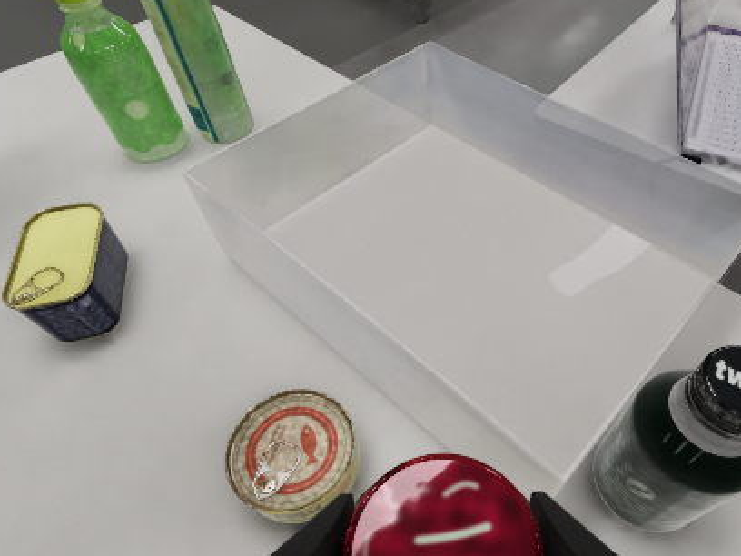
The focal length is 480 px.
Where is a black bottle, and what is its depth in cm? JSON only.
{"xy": [674, 455], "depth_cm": 22.1}
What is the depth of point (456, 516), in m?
0.091
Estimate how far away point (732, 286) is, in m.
0.898
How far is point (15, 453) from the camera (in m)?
0.318
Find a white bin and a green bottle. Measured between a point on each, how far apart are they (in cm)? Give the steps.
White bin: pixel (471, 286), depth ≈ 39.7 cm
Green bottle: pixel (148, 109), depth ≈ 44.9 cm
Difference across the image ≈ 34.0 cm
Depth difference = 44.9 - 39.7 = 5.2 cm
Straight-line distance = √(difference across the image² + depth difference²) = √(34.0² + 5.2²) = 34.4 cm
